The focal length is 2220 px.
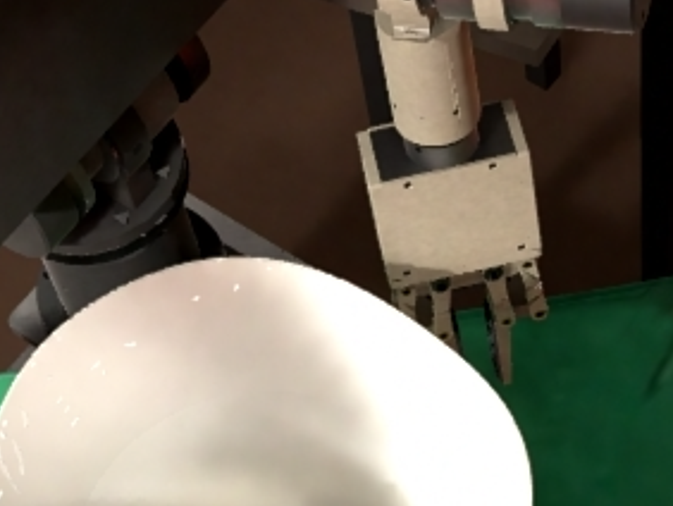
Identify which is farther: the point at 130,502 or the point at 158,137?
the point at 158,137

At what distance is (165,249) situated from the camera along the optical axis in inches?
56.85

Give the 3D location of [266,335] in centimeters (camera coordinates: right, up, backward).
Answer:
(-3.6, -4.2, -114.1)

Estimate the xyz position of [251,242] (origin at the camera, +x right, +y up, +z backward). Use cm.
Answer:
(-7.8, 1.0, -205.2)

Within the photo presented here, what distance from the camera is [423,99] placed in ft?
3.450

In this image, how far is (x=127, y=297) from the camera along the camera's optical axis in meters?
1.109

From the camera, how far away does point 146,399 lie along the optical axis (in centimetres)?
115.3

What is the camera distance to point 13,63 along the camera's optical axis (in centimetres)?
113.0

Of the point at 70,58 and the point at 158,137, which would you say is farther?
the point at 158,137

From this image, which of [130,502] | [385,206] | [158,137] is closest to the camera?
[385,206]

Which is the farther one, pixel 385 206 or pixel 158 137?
pixel 158 137

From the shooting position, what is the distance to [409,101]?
1056mm

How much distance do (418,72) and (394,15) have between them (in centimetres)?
3.3

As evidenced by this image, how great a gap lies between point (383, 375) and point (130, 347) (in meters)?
0.129

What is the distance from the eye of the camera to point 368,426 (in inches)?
45.88

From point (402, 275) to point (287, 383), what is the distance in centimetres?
8.4

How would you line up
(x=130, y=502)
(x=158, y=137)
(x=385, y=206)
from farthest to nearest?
1. (x=158, y=137)
2. (x=130, y=502)
3. (x=385, y=206)

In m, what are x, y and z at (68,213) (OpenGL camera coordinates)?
(-0.158, 0.023, -1.314)

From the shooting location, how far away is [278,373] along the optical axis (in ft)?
3.807

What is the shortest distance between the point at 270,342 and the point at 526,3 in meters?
0.258

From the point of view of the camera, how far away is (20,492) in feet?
3.618

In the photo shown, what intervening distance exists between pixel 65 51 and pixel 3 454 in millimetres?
218

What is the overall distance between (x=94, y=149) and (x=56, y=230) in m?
0.055
